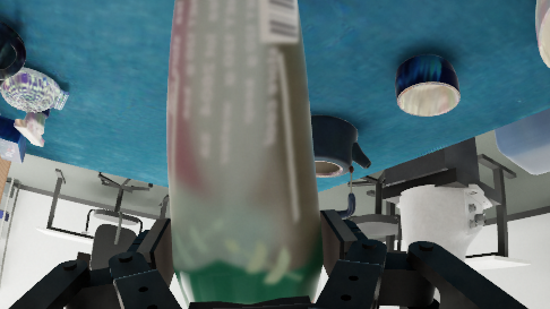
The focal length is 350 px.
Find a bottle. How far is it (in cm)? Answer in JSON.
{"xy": [238, 53], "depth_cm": 12.4}
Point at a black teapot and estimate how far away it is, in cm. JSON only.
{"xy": [334, 134], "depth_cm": 41.1}
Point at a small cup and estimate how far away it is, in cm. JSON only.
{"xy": [427, 79], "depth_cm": 26.5}
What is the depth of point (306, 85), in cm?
14.3
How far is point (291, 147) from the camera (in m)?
0.127
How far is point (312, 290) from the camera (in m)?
0.129
